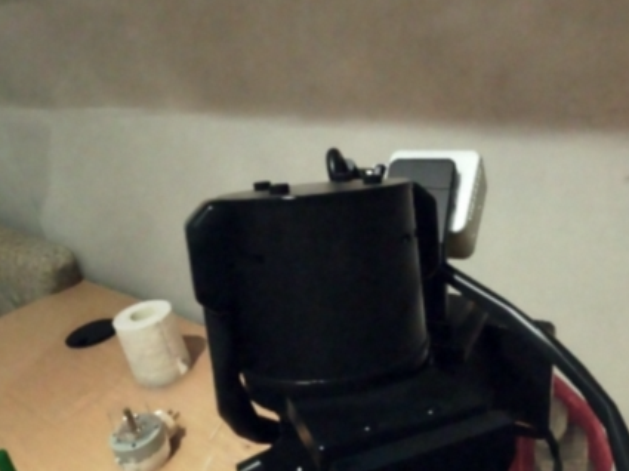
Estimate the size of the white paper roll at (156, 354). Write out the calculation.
Physical size ≈ 12.2 cm
Endpoints: (138, 303), (166, 383)
Apparent size = √((166 - 138)² + (383 - 303)²) = 85 px
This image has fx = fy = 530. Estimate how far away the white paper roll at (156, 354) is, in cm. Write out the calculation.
Depth = focal length × physical size / apparent size = 530 × 12.2 / 85 = 76.1 cm
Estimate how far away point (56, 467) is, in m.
0.624
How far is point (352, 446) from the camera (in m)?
0.113
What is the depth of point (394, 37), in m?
0.484
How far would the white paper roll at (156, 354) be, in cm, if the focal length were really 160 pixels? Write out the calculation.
Depth = focal length × physical size / apparent size = 160 × 12.2 / 85 = 23.0 cm
